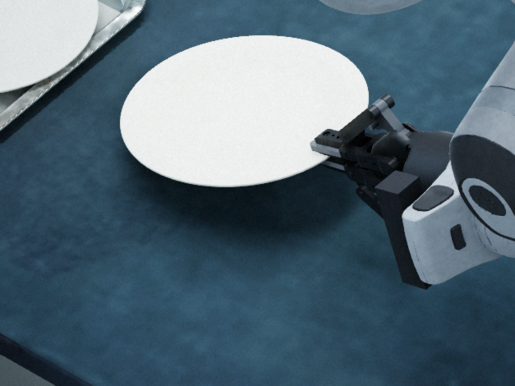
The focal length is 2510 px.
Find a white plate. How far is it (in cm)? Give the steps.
Position in the image: (260, 121)
Endpoints: (120, 128), (368, 93)
Size in the image = √((368 - 120)² + (128 - 93)²) = 250 px
Physical size ≈ 21.1 cm
Distance from the camera = focal length × physical size / size in the image = 2510 × 21.1 / 250 = 211.8 cm
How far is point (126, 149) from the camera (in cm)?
214.0
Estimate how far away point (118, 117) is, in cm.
216.6
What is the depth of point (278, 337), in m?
2.001
